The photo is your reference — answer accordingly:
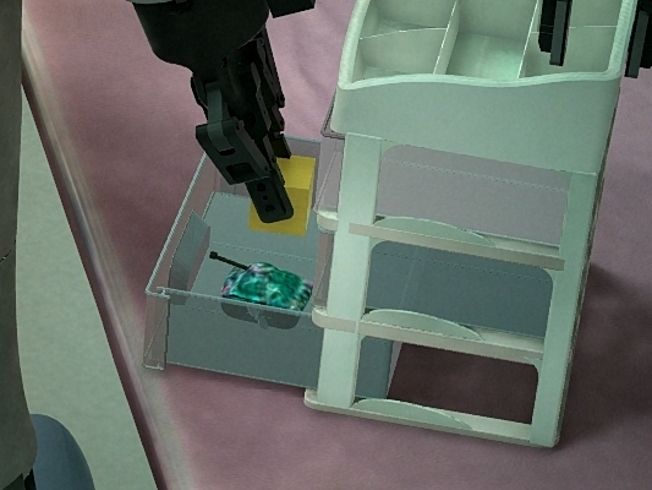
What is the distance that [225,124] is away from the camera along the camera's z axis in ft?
5.926

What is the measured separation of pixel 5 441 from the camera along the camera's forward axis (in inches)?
65.46

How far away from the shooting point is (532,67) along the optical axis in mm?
1720

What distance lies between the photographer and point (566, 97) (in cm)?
165.2

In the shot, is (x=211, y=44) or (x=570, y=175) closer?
(x=570, y=175)

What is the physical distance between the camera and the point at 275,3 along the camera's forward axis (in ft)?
5.828

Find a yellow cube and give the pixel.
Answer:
(299, 178)

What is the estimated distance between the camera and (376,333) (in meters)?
1.752

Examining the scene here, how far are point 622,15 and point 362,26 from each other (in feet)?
0.484

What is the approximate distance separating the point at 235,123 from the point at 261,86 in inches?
2.86

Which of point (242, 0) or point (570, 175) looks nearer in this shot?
point (570, 175)

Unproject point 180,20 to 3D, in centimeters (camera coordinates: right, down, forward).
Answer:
(-8.5, -13.1, 179.9)

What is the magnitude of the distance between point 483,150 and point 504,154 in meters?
0.012

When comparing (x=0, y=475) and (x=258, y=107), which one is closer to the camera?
(x=0, y=475)

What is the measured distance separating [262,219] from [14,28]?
422 mm

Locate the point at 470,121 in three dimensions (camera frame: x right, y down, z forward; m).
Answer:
(0.078, -0.066, 1.670)

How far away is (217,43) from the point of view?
5.930ft

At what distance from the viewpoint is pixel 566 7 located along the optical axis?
1.511 m
